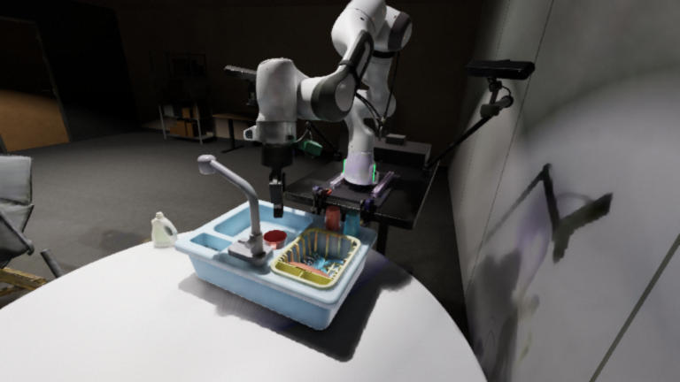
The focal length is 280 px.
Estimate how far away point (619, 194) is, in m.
0.686
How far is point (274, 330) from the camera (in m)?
0.523
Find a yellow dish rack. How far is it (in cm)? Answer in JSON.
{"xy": [320, 282], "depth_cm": 52.0}
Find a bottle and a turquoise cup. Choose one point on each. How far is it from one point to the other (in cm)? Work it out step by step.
Bottle: pixel (164, 226), depth: about 73.0 cm
Turquoise cup: pixel (351, 222), depth: about 63.7 cm
Difference across the image: about 49.2 cm
Depth difference = 73.0 - 63.7 = 9.3 cm
Straight-line distance = sqrt(difference across the image^2 + depth difference^2) = sqrt(49.2^2 + 9.3^2) = 50.1 cm
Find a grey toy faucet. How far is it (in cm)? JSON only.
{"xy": [251, 254], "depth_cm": 55.2}
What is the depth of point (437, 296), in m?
2.090
